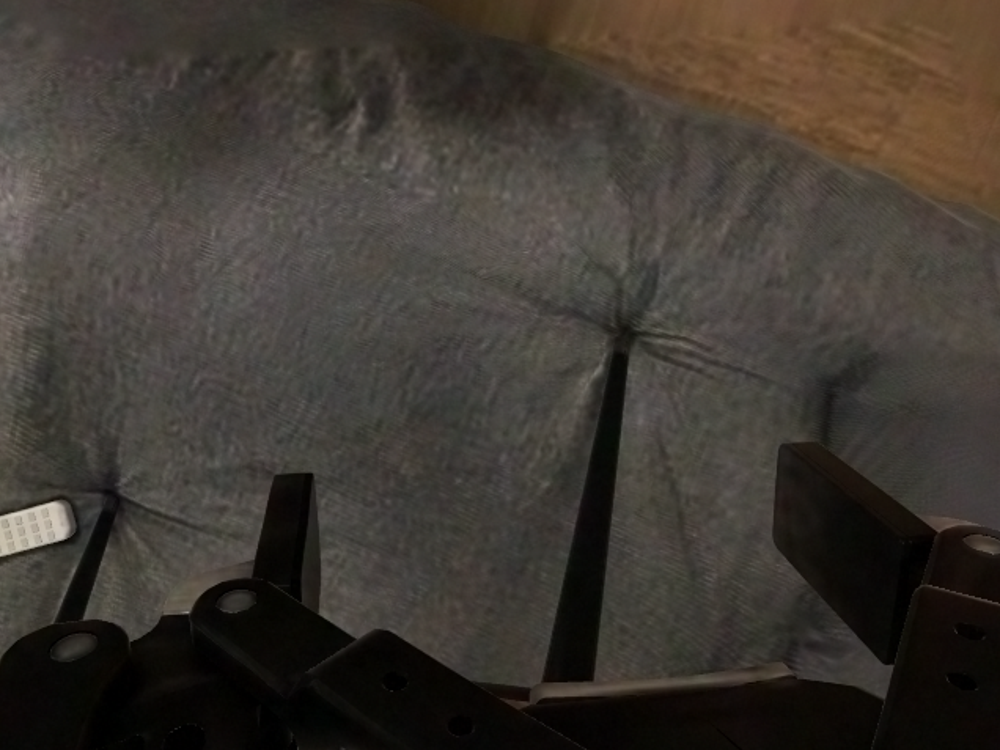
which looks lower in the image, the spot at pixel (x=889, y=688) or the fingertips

the spot at pixel (x=889, y=688)

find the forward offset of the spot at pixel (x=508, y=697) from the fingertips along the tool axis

0.19 m

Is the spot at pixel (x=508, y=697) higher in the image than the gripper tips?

no

